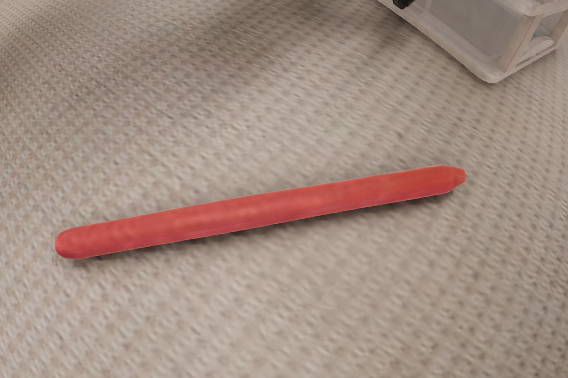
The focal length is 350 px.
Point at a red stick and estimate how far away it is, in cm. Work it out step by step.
Position in the image: (160, 228)
Edges: (257, 194), (263, 225)
Size in pixels = √((263 − 257)² + (225 − 194)²) = 32 px
Actual size ≈ 1.4 cm
Depth = focal length × actual size ÷ size in pixels = 350 × 1.4 ÷ 32 = 15.3 cm
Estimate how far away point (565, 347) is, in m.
0.118
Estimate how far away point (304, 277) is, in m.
0.146
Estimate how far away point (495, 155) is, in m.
0.174
